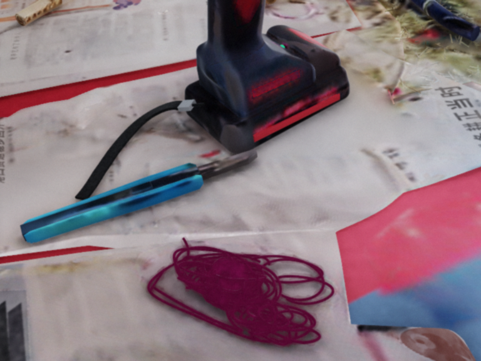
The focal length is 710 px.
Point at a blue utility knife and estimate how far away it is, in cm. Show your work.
Location: (67, 215)
Edges: (22, 233), (257, 155)
Apparent span = √((257 - 22)² + (233 - 155)²) = 248 px
Actual span ≈ 17.3 cm
Distance from the camera = focal length × actual span / apparent span = 710 × 17.3 / 248 = 49.5 cm
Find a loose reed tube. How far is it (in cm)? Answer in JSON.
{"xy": [36, 9], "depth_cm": 70.4}
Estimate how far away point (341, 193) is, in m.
0.52
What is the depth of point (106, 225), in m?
0.50
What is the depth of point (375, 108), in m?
0.59
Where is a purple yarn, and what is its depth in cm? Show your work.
Location: (229, 286)
Edges: (153, 274), (313, 306)
Apparent span = √((313 - 153)² + (306 - 274)²) = 163 px
Actual span ≈ 10.7 cm
Distance from the camera = focal length × actual span / apparent span = 710 × 10.7 / 163 = 46.6 cm
